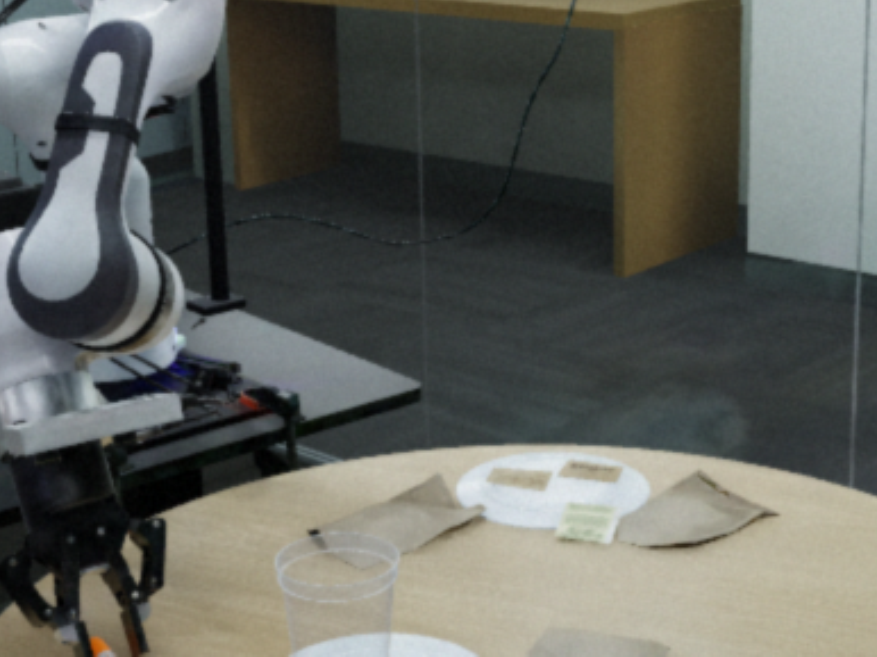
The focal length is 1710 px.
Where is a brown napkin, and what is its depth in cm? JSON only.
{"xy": [719, 514], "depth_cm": 160.4}
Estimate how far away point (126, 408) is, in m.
1.313
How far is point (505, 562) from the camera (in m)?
1.521
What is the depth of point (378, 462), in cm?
176.0
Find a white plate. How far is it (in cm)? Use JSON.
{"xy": [475, 487], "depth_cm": 167.2}
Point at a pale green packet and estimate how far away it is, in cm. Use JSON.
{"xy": [591, 517], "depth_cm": 159.0}
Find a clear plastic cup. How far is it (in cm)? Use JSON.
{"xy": [319, 594], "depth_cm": 121.5}
